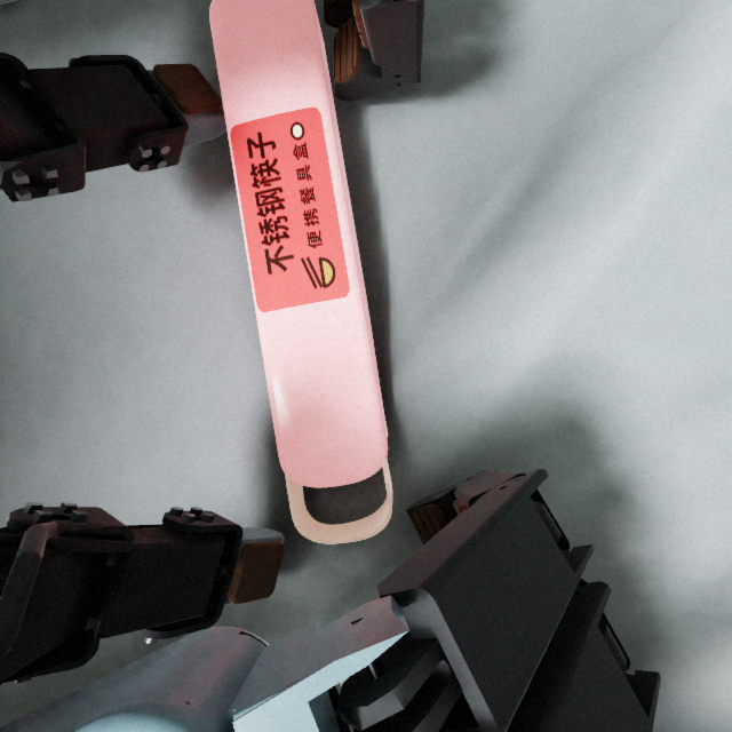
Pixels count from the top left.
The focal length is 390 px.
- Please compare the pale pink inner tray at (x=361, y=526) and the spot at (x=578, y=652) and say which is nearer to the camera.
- the spot at (x=578, y=652)
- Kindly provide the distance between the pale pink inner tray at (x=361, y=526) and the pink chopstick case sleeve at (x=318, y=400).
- 52 mm
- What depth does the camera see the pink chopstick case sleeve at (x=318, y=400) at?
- 142 mm
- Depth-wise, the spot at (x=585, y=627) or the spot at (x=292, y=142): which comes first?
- the spot at (x=585, y=627)
